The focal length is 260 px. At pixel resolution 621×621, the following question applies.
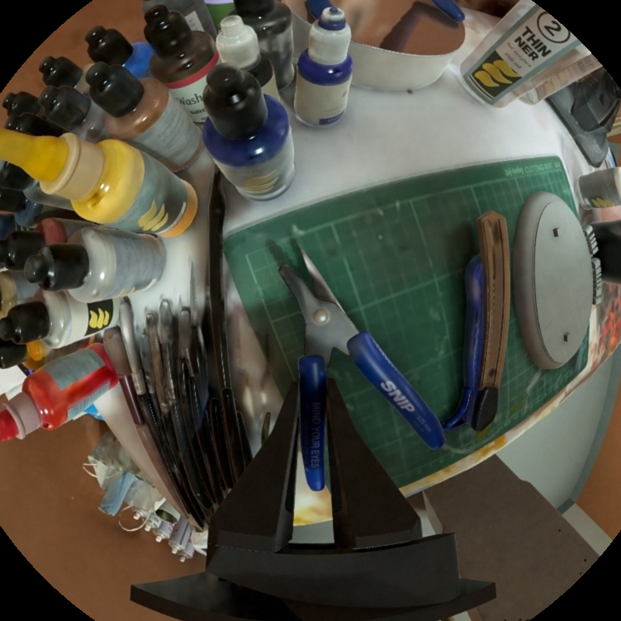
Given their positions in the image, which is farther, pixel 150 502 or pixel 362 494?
pixel 150 502

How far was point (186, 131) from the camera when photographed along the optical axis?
0.102 m

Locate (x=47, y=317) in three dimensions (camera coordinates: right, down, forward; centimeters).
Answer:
(-12.6, 0.3, 8.0)

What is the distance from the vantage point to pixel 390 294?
145 mm

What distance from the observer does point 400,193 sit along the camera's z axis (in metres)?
0.135

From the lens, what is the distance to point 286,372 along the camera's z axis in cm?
15.0

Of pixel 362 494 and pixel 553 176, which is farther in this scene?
pixel 553 176

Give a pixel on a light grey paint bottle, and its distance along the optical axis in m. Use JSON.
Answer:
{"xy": [73, 270], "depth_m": 0.070}

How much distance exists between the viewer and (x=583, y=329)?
0.142 metres

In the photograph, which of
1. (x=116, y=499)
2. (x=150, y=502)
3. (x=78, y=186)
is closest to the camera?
(x=78, y=186)

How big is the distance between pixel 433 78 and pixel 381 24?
0.057 meters

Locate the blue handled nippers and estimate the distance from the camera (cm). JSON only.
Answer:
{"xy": [381, 375], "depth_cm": 11.9}

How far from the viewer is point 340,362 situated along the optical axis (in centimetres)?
15.0

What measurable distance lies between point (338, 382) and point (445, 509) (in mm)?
406

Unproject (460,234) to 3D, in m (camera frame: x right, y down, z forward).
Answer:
(0.094, -0.047, 0.140)

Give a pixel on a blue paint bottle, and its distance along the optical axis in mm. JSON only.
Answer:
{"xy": [253, 174], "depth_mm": 92}

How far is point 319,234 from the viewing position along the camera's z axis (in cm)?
13.8

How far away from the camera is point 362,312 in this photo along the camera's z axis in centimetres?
14.6

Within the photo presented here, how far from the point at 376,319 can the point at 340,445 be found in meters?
0.084

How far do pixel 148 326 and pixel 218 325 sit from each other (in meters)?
0.049
